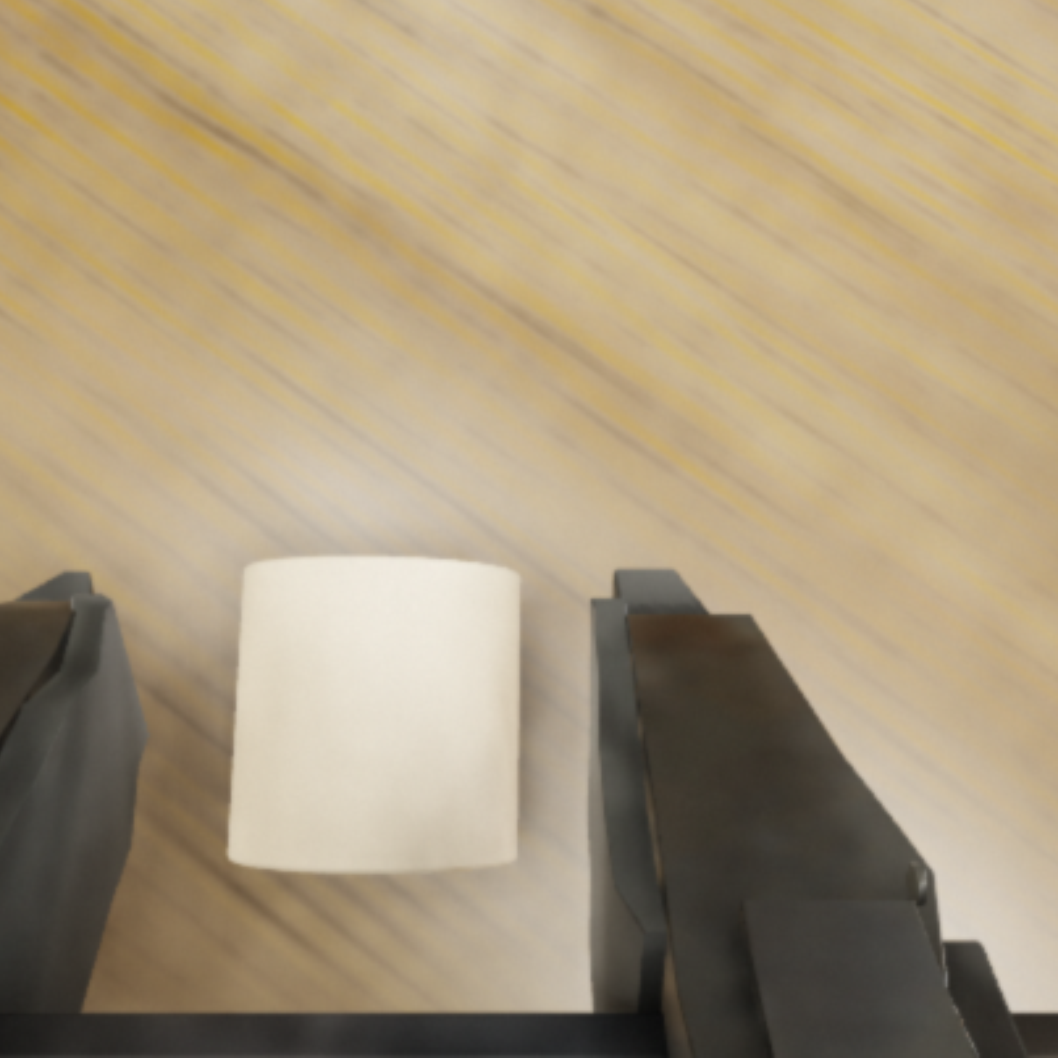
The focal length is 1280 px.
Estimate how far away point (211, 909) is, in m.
0.145
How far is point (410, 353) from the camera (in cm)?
16.0
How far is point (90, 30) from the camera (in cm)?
17.0
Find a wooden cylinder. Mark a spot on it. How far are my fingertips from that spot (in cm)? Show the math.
Where the fingertips would meet: pixel (365, 661), depth ≈ 11.4 cm
Wooden cylinder: pixel (397, 788), depth ≈ 12.0 cm
Ahead = object depth − fingertip depth = 12.0 − 11.4 = 0.6 cm
Right of the fingertips ≈ 0.2 cm
Down from the fingertips ≈ 1.3 cm
Straight-line distance = √(ahead² + right² + down²) = √(0.6² + 0.2² + 1.3²) = 1.4 cm
